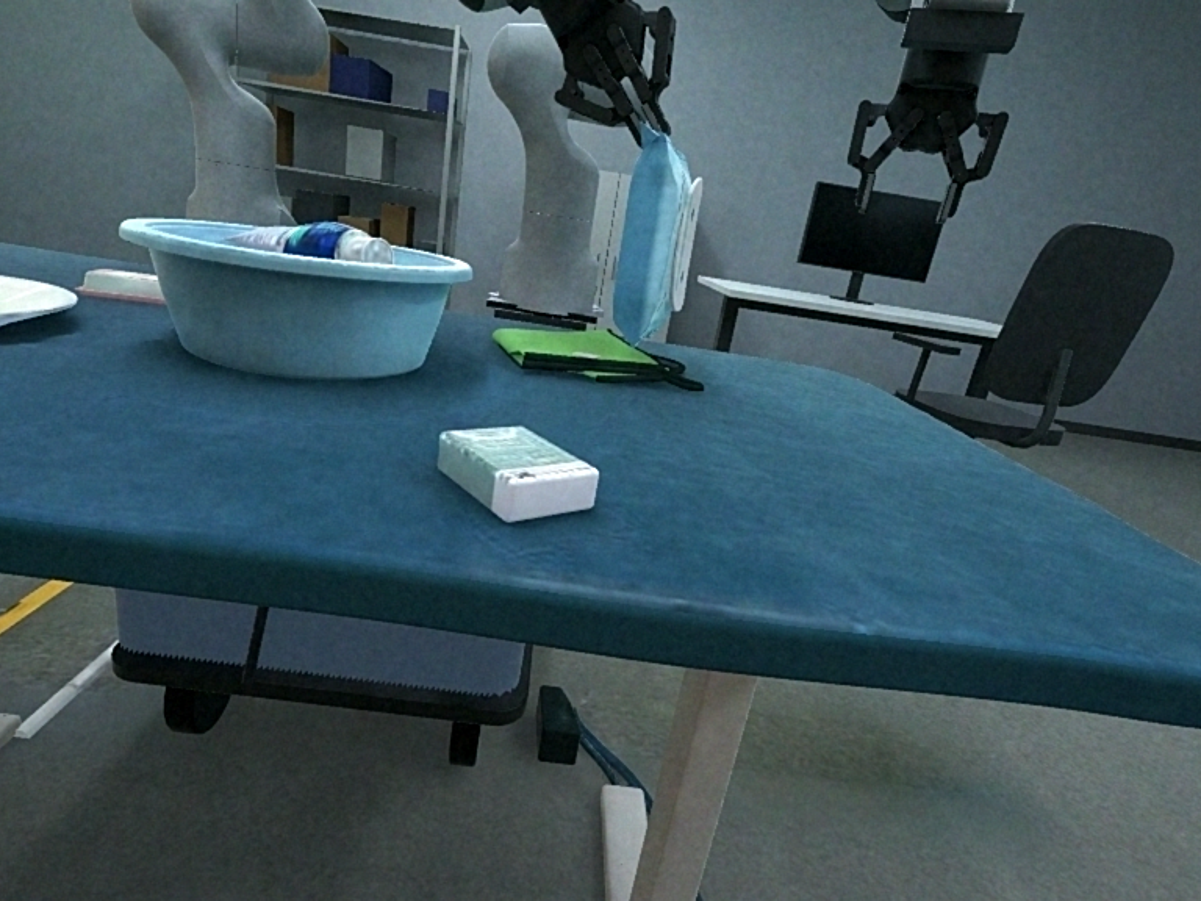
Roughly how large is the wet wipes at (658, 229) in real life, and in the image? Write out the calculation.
Real size ~ 16.7 cm
Edge pixels: (641, 339), (672, 145)
Apparent size = sqrt((672 - 641)**2 + (339 - 145)**2) = 196 px
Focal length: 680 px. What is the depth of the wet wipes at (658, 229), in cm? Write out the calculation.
Distance from the camera = focal length * real size / apparent size = 680 * 16.7 / 196 = 57.9 cm
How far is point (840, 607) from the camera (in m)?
0.290
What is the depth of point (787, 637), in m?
0.273
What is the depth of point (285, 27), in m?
0.963
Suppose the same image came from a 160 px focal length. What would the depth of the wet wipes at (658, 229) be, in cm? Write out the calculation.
Distance from the camera = focal length * real size / apparent size = 160 * 16.7 / 196 = 13.6 cm
